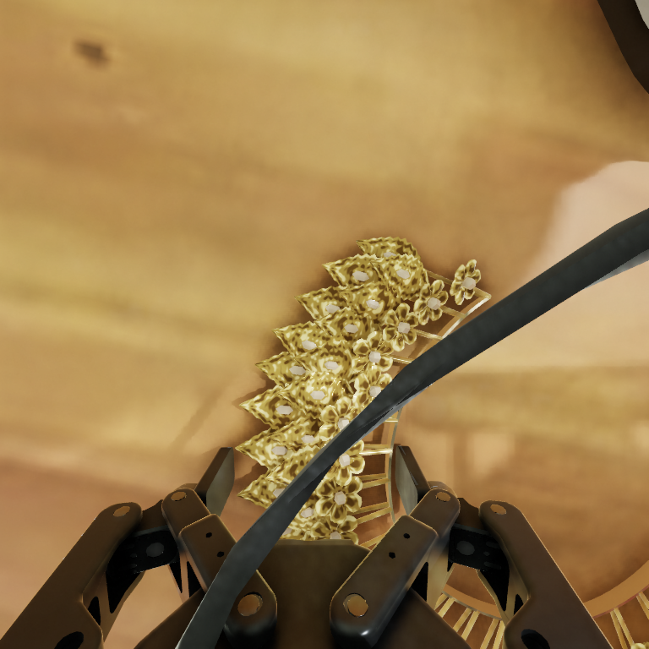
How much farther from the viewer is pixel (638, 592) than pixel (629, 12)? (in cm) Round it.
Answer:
4 centimeters
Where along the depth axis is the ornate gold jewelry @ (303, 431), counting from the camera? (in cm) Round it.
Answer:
15 centimeters
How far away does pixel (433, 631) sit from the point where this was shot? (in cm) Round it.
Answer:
8 centimeters
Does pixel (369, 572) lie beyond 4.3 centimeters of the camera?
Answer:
yes
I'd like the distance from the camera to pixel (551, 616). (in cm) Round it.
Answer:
8 centimeters
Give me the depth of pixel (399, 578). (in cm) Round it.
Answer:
8 centimeters
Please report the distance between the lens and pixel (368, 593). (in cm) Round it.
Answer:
8 centimeters
